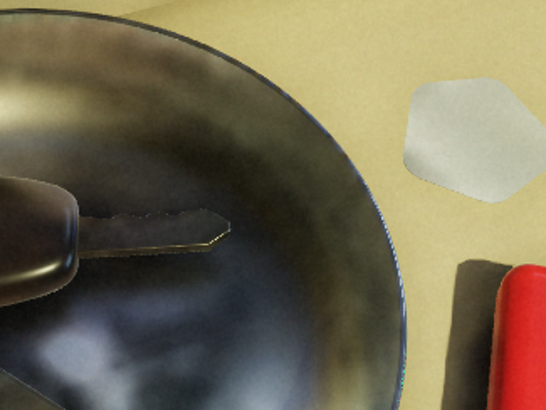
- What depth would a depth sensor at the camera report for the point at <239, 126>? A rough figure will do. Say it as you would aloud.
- Twenty-three centimetres.
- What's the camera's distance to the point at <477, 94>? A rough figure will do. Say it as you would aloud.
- Twenty-five centimetres.
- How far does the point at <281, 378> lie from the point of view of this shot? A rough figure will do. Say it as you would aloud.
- Twenty-one centimetres.
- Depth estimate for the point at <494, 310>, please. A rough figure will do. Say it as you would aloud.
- Twenty-two centimetres.
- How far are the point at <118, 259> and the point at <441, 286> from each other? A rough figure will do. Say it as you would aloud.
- Six centimetres.
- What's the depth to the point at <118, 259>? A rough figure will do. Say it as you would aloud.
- Twenty-two centimetres.
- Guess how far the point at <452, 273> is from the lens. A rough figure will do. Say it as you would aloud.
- Twenty-three centimetres.
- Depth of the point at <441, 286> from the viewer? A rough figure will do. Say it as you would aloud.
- Twenty-three centimetres.
